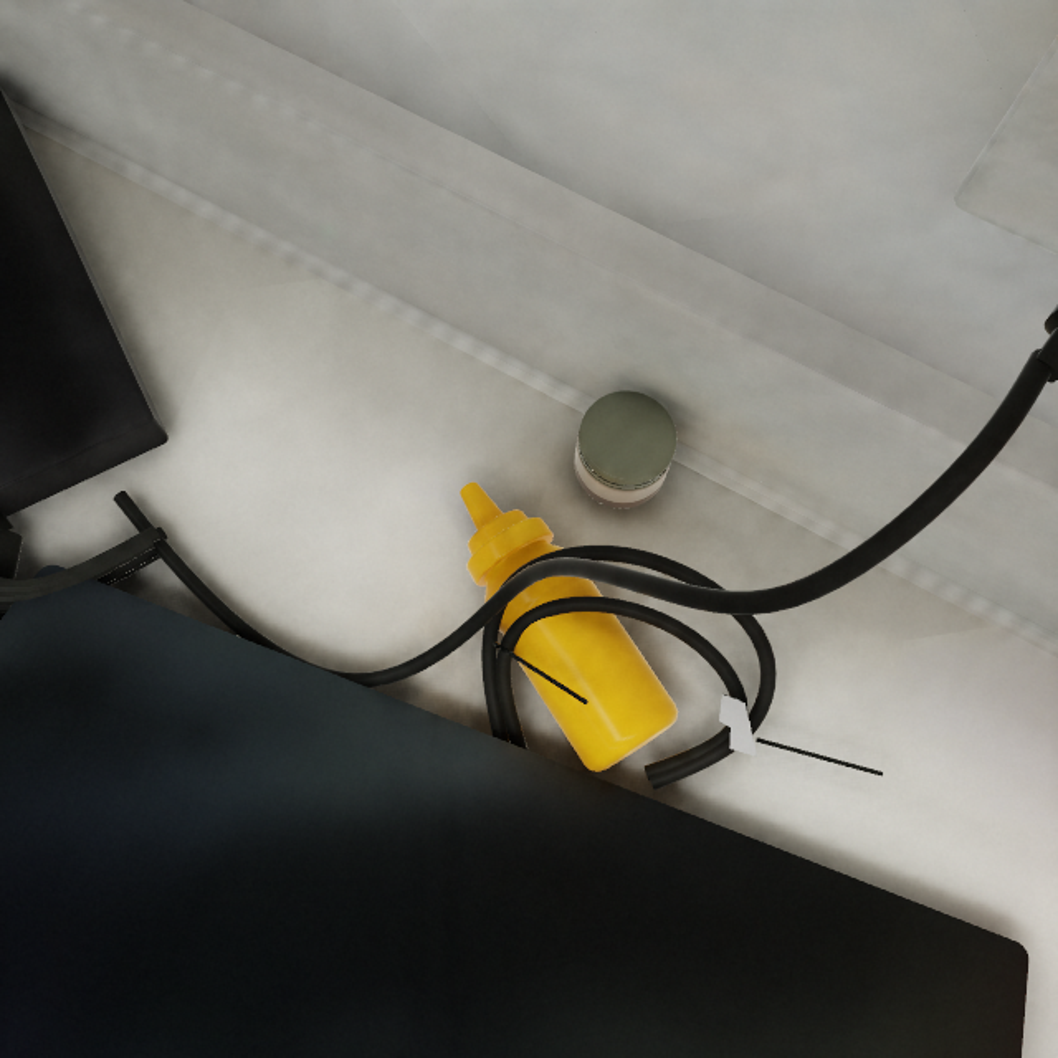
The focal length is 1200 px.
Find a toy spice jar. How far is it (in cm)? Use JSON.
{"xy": [610, 432], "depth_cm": 42.4}
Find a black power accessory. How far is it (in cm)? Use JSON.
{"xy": [60, 303], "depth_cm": 44.2}
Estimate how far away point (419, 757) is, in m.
0.40
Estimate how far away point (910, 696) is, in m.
0.43
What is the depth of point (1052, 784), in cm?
42.4
